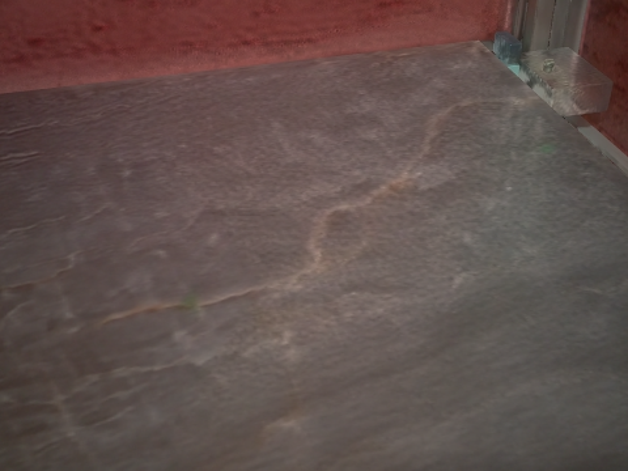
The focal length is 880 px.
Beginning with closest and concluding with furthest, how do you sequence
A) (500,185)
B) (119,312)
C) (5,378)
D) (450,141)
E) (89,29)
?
(5,378) → (119,312) → (500,185) → (450,141) → (89,29)

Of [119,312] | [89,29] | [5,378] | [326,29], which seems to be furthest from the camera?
[326,29]

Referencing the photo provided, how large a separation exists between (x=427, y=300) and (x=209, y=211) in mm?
98

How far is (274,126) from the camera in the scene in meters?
0.411

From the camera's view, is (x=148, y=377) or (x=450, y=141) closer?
(x=148, y=377)

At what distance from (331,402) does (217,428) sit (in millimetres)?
35

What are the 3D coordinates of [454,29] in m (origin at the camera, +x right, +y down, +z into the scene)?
(0.083, -0.121, 0.521)

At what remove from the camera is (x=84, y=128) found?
0.408 m

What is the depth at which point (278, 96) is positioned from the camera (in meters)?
0.436

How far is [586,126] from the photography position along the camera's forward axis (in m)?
0.517

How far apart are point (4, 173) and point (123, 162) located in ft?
0.165

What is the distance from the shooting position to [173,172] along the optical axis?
1.235ft

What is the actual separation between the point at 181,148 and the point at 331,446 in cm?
18.4

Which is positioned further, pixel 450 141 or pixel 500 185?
pixel 450 141

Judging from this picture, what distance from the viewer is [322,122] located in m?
0.414

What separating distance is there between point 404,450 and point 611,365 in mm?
77

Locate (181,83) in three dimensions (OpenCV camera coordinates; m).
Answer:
(-0.068, -0.078, 0.448)

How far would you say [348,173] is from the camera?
1.235ft

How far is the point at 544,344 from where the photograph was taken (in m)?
0.289

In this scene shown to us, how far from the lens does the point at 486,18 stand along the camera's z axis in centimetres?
52.2

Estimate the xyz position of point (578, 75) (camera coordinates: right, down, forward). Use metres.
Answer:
(0.145, -0.087, 0.483)

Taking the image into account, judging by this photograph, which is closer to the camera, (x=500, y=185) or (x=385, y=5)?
(x=500, y=185)

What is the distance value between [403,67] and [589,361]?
227 mm
